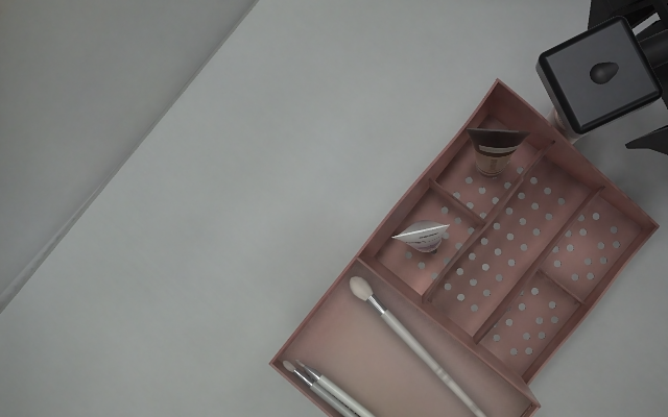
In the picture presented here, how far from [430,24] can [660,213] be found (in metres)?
0.246

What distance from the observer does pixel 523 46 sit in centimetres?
59.9

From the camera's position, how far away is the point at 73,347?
2.109ft

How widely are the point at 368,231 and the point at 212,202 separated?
14.3 cm

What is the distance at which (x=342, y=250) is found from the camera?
61.1cm

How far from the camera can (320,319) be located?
51.7 centimetres

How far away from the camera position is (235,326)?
62.1 cm

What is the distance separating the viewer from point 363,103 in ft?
2.024

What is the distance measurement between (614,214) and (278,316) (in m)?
0.293

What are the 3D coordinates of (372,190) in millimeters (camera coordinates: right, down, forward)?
(33, -16, 610)

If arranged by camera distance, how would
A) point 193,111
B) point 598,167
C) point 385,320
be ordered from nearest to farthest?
point 385,320, point 598,167, point 193,111

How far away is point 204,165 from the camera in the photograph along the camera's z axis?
0.636m

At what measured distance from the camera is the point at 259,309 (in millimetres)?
619

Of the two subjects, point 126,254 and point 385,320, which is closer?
point 385,320

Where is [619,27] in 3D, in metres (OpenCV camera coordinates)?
(0.127, -0.080, 0.314)

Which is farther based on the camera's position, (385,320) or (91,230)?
(91,230)

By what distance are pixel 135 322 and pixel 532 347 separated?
346mm
